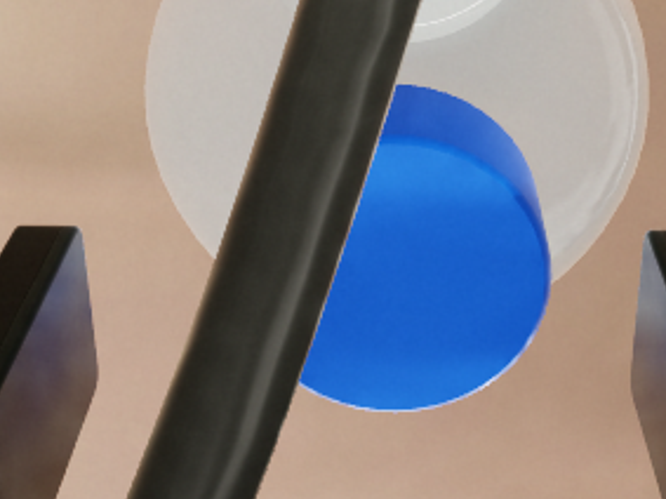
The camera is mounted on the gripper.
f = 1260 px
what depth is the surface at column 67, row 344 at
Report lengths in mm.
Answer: 134
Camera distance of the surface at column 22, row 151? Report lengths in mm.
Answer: 370
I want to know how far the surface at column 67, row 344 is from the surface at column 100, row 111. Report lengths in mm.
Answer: 238
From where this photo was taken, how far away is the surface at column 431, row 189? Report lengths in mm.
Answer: 144
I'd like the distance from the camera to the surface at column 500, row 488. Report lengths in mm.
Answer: 418
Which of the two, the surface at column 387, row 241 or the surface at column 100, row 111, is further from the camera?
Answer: surface at column 100, row 111
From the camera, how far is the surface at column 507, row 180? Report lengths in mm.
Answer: 143
